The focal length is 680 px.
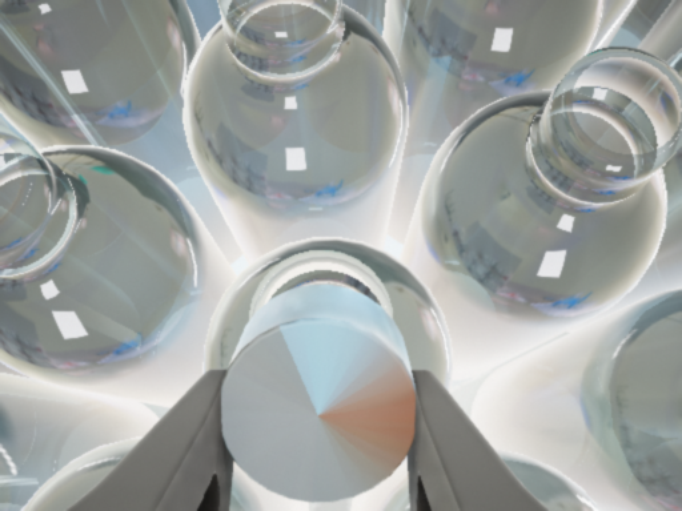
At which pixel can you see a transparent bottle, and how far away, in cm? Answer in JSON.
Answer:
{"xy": [496, 202], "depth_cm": 15.3}

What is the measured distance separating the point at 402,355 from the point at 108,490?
43mm

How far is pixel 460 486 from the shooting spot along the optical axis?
0.220 ft

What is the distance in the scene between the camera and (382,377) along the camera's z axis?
0.091 meters

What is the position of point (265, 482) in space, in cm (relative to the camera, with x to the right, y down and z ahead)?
(-1.1, 3.2, 9.5)

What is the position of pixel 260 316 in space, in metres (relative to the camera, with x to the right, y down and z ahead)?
(-0.012, 0.009, 0.101)

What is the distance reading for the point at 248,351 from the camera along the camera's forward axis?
9.1cm

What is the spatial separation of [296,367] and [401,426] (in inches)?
0.66

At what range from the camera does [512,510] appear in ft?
0.207

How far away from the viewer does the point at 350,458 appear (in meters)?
0.094

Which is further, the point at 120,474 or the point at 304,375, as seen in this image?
the point at 304,375

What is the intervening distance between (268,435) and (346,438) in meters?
0.011

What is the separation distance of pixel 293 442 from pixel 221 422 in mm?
10

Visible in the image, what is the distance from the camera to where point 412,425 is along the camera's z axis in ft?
0.305

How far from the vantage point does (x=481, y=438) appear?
77 mm

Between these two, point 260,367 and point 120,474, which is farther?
point 260,367

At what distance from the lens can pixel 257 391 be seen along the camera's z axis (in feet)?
0.302
